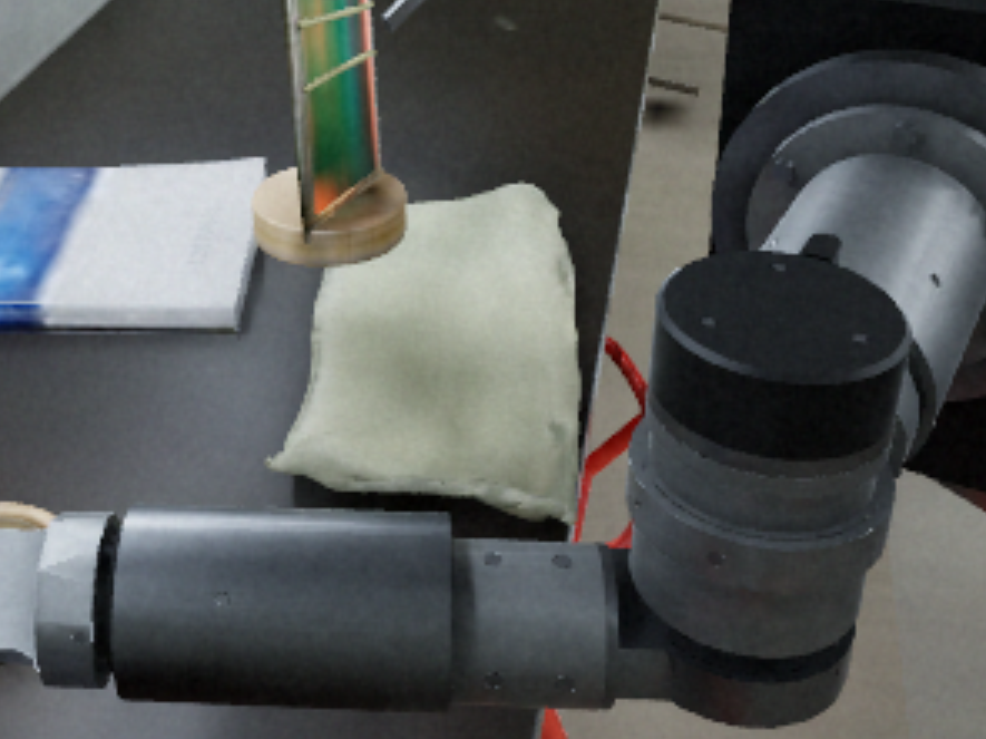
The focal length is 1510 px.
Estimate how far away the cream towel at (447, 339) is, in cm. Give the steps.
Real size ≈ 18.5 cm
Edges: (314, 319), (577, 359)
Apparent size = √((577 - 314)² + (359 - 319)²) = 266 px
Depth = focal length × real size / apparent size = 1510 × 18.5 / 266 = 105.0 cm
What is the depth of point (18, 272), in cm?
111.7
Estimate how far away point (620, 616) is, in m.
0.502
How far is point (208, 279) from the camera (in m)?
1.095
